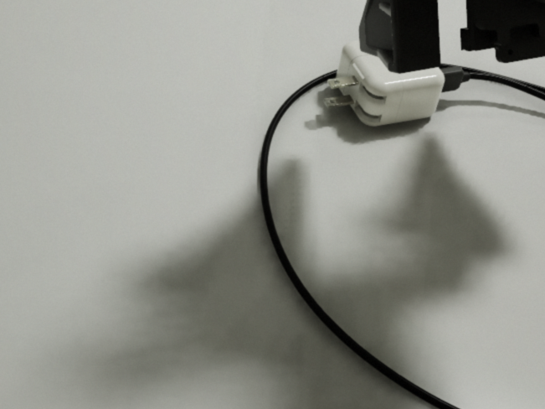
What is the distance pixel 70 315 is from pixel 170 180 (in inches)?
3.83

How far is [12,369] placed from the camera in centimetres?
40.7

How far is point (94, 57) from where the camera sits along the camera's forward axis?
0.561 m

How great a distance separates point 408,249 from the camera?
0.487m

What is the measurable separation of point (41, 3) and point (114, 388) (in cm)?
27.5

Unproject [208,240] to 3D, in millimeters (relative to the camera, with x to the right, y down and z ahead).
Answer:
(-30, 17, 474)

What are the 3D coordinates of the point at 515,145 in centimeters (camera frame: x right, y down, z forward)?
(12.9, -3.1, 55.4)

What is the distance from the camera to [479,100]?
0.578 m

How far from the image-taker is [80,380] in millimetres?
407

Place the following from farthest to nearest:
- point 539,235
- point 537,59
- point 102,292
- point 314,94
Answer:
point 537,59
point 314,94
point 539,235
point 102,292

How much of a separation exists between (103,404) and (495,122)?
27.9 centimetres

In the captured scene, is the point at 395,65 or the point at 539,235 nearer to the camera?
the point at 395,65

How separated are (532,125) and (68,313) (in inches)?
11.06

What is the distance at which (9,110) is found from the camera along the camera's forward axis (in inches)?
20.50

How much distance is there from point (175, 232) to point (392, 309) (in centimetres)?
10.5

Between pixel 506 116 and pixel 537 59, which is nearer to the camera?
pixel 506 116

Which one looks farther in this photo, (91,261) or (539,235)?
(539,235)

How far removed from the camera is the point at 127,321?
433 mm

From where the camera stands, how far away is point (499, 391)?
0.434 meters

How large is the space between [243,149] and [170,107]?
0.158 ft

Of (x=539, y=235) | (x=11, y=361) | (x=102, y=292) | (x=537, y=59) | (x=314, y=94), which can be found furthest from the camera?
(x=537, y=59)

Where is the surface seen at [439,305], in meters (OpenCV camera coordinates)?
(0.075, 0.045, 0.465)

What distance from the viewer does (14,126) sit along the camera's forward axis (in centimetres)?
51.3
